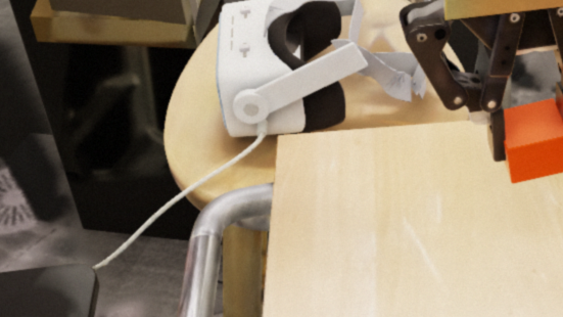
The image puts the point at (430, 100) at a depth of 1.087 m.
distance from the white vr headset at (265, 66) to the red block at (533, 138) is roughly 0.438 m
Measured point to point, the point at (517, 295) and the point at (478, 152) are 0.153 m apart.
